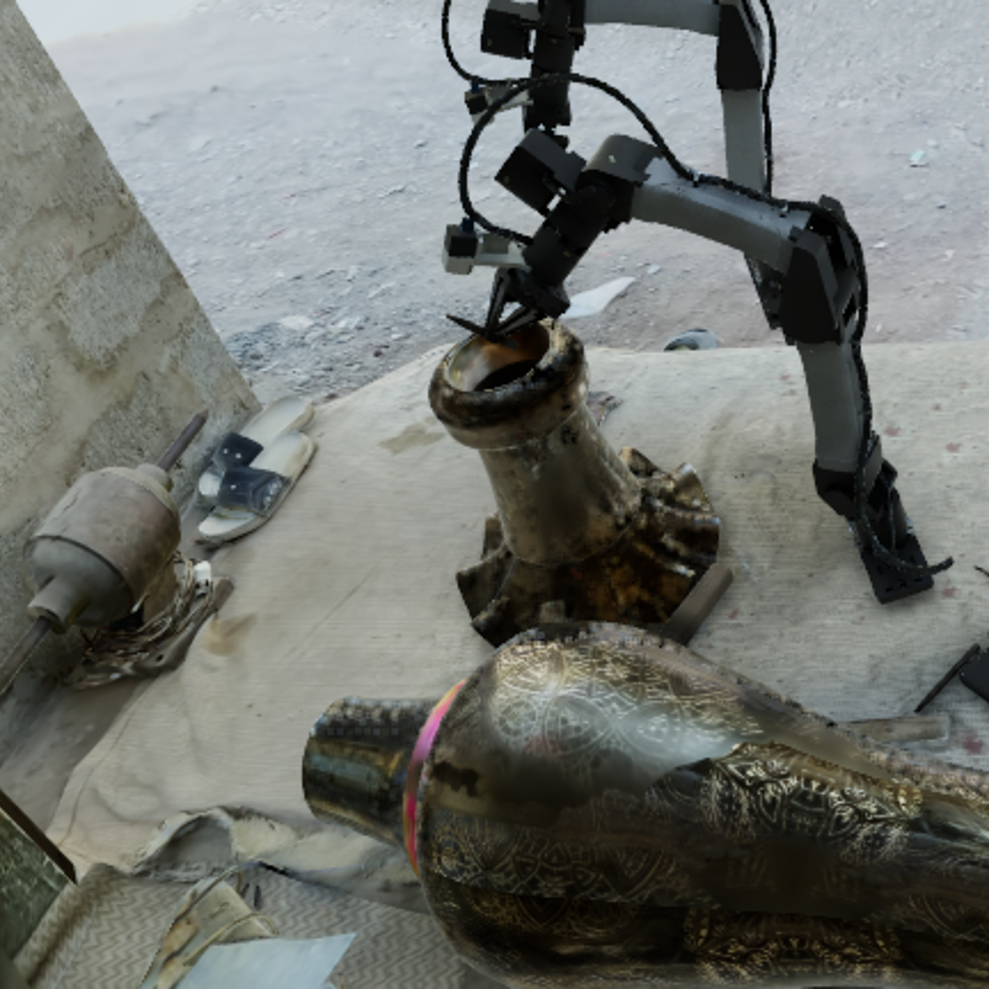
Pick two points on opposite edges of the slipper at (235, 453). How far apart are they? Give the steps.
Actual size ≈ 21.9 cm
Edge pixels: (199, 484), (302, 398)
Size in the image = √((302 − 199)² + (484 − 398)²) = 134 px
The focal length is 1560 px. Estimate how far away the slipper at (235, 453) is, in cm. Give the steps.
Depth = focal length × actual size ÷ size in the image = 1560 × 21.9 ÷ 134 = 255.0 cm
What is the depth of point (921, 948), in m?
1.283
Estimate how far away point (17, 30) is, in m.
2.102
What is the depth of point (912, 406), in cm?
207.3
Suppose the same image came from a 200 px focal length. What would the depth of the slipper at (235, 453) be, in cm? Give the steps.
Depth = focal length × actual size ÷ size in the image = 200 × 21.9 ÷ 134 = 32.7 cm
